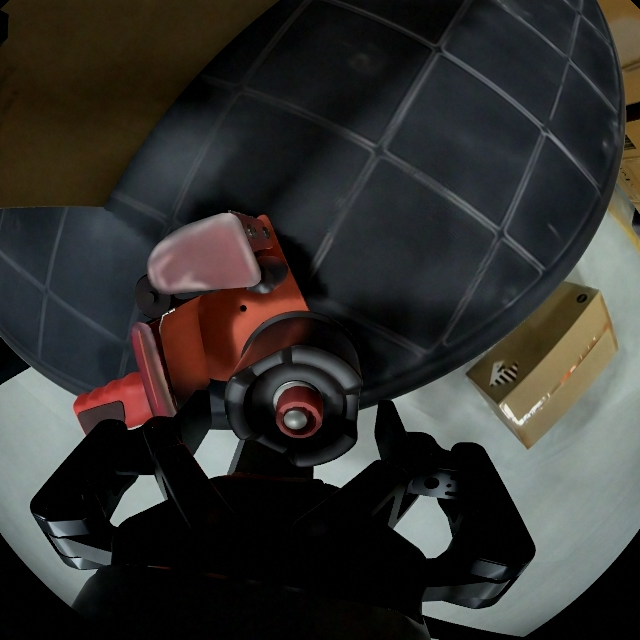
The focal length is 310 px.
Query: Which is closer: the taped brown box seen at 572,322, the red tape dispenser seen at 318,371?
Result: the red tape dispenser
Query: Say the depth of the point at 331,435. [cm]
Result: 16.0 cm
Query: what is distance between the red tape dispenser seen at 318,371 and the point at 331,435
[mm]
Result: 38 mm
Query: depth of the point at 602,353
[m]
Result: 0.713 m
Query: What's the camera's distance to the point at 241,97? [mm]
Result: 160 mm
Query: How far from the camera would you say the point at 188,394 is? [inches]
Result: 6.6 in
